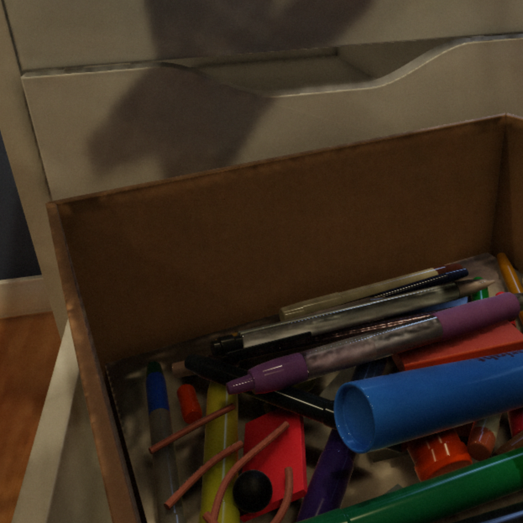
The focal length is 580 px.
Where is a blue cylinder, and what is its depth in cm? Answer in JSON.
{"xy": [379, 418], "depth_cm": 16.1}
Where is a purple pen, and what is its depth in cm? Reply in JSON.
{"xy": [274, 379], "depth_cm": 20.8}
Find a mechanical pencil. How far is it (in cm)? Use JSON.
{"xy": [246, 339], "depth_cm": 23.4}
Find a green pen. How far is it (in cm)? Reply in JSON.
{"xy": [386, 522], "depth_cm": 16.5}
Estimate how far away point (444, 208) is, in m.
0.32
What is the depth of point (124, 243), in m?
0.25
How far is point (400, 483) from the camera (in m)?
0.20
